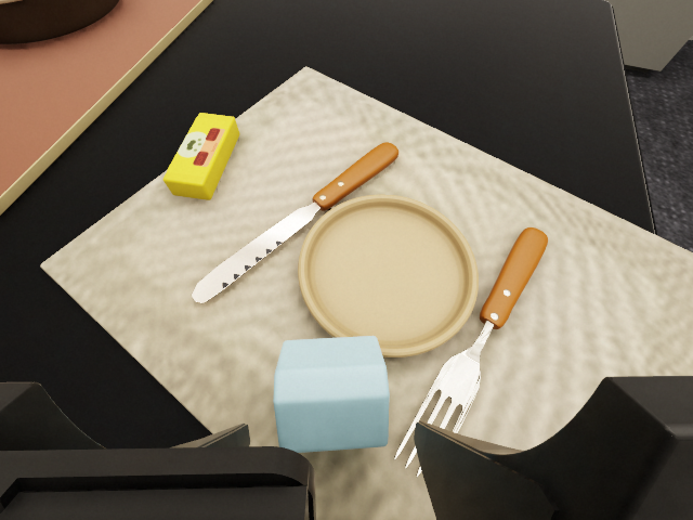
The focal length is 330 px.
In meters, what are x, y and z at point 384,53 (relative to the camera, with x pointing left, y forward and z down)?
(-0.044, 0.377, -0.238)

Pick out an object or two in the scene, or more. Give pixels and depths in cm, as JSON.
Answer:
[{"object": "beige round plate", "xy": [401, 243], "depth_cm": 24.5}, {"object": "light blue box", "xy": [323, 398], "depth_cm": 12.8}, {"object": "fork", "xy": [458, 381], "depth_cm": 20.1}, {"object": "yellow block", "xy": [218, 133], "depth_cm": 27.5}, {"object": "knife", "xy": [371, 165], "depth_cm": 27.5}]

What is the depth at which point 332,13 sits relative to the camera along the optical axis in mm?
416

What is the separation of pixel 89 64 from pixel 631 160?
1.782 feet

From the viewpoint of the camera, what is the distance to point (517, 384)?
20.4cm

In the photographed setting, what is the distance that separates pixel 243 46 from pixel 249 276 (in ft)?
0.98

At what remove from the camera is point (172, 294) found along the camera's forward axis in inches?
8.96

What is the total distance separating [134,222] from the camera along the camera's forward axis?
0.837 ft

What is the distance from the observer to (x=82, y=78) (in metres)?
0.33

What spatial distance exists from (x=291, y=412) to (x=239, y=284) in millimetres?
124

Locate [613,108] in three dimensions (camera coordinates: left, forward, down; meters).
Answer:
(-0.277, 0.338, -0.157)

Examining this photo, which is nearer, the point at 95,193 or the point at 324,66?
the point at 95,193

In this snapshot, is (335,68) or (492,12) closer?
(335,68)

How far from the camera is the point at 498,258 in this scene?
24.7 centimetres

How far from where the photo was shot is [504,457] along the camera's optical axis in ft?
0.25

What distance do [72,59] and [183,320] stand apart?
0.33 meters

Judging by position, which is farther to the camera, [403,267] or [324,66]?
[324,66]

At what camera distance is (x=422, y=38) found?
1.290ft
